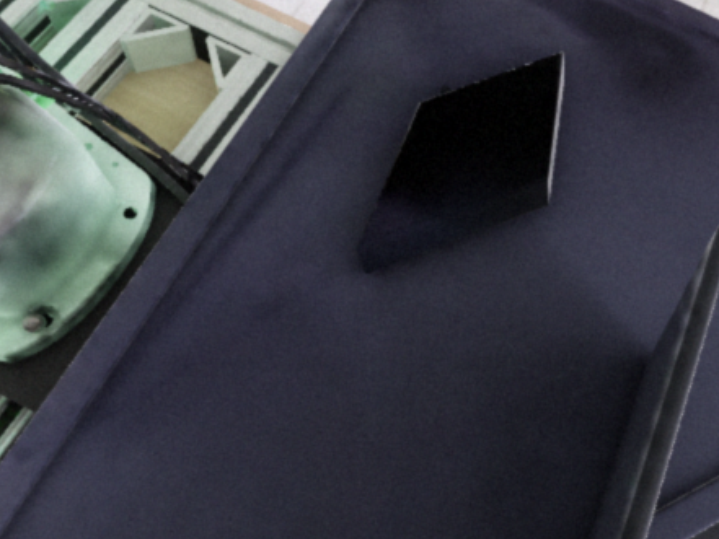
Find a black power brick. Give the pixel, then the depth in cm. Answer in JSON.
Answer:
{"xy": [460, 189], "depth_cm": 31.1}

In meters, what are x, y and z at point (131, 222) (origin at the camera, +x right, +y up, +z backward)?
(-0.140, 0.029, -0.401)

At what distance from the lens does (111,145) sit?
43.0 cm

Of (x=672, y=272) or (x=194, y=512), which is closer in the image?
(x=194, y=512)

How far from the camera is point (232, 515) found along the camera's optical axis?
26.4 centimetres

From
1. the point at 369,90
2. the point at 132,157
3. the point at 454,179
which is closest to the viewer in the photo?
the point at 454,179

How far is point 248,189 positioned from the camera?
1.073 feet

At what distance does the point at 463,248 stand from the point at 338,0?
0.568 feet

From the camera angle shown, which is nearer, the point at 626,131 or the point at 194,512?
the point at 194,512

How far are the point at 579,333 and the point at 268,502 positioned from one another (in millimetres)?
166

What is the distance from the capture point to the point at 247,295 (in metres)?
0.304

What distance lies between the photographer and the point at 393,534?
0.264m

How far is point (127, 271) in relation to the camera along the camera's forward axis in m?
0.395

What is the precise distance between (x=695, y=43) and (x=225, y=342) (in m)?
0.344

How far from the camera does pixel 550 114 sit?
0.334 meters

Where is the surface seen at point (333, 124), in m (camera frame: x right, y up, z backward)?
(-0.014, 0.079, -0.347)

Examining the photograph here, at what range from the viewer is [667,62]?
38.4cm

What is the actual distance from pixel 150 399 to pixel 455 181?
0.570 ft
